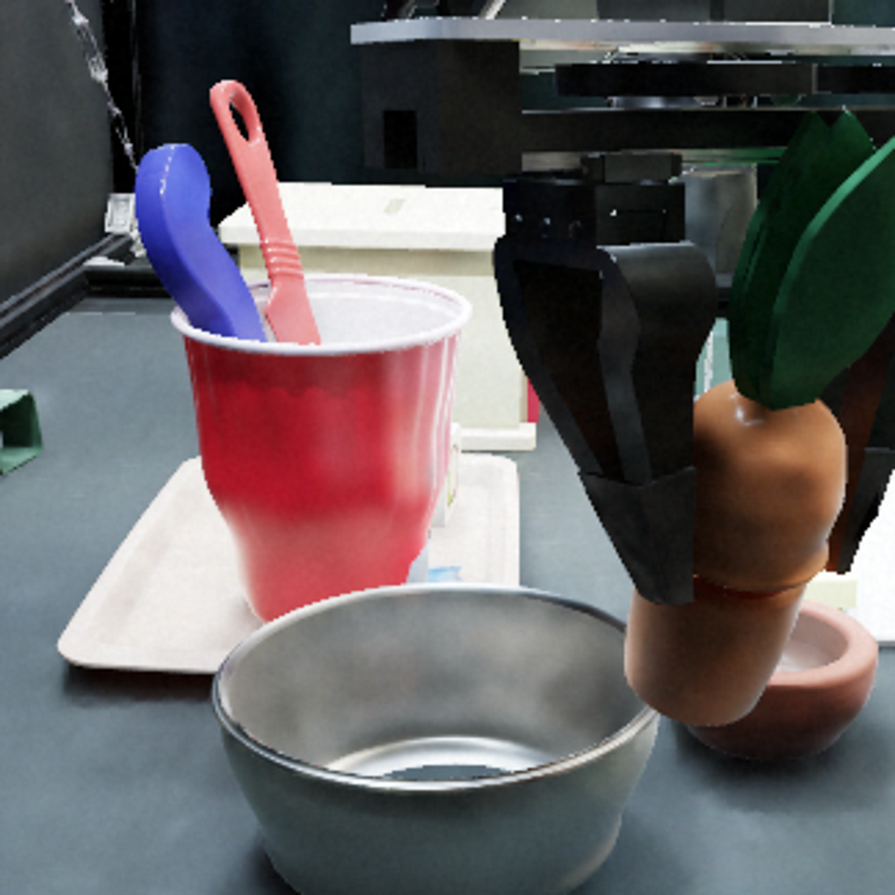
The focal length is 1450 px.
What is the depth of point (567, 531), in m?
0.621
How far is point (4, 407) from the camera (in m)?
0.656
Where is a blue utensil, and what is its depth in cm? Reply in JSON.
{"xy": [180, 214], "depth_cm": 47.3}
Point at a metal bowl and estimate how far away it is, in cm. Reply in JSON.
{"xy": [357, 678], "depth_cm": 43.1}
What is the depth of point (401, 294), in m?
0.542
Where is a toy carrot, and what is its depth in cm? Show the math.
Pixel: (749, 426)
Edges: (730, 587), (864, 127)
Span in pixels = sqrt((864 - 730)^2 + (587 - 127)^2) = 479 px
Actual span: about 9.5 cm
Distance from the camera = focal length * actual span / span in pixels = 1450 * 9.5 / 479 = 28.8 cm
